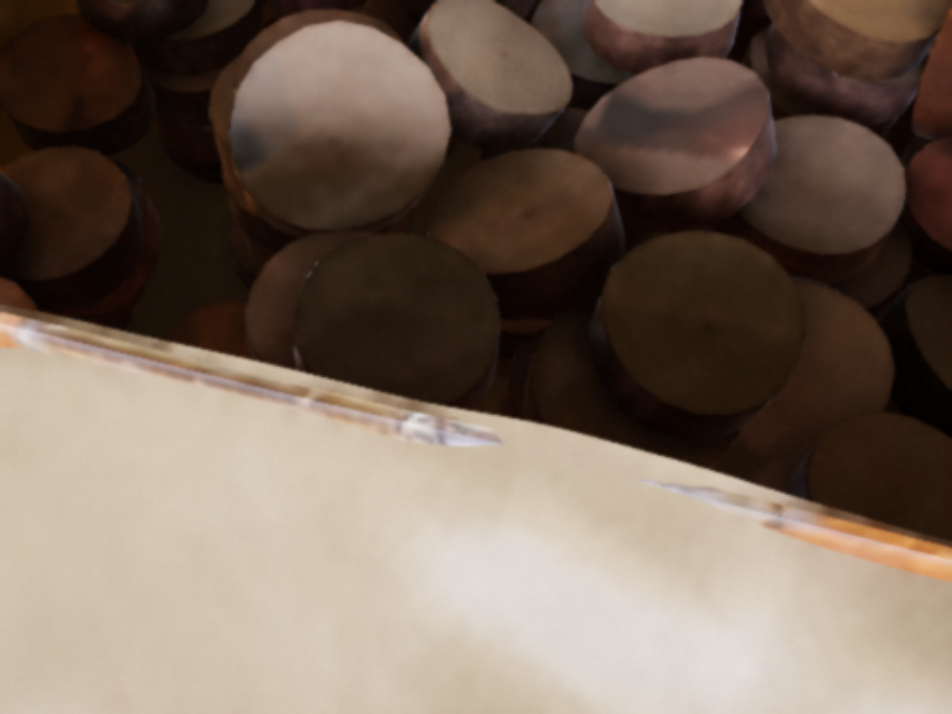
<question>Jaw opening for the disc seen at column 694, row 344? Roughly is fine. Reply in plain English.</question>
<answer>Maybe 0.06 m.</answer>
